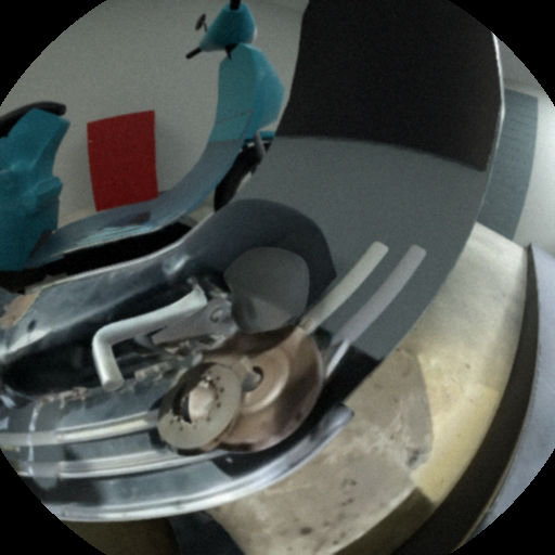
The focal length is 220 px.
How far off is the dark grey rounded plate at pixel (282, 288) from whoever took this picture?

That's 164 millimetres.

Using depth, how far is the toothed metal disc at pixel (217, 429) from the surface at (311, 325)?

They're about 119 millimetres apart.

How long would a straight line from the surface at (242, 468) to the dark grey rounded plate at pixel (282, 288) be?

About 146 millimetres apart.

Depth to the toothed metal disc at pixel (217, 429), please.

Somewhere near 130 millimetres.

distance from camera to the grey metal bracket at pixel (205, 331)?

Its depth is about 192 millimetres.

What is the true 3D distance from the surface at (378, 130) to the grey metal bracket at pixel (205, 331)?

Roughly 306 millimetres in a straight line.

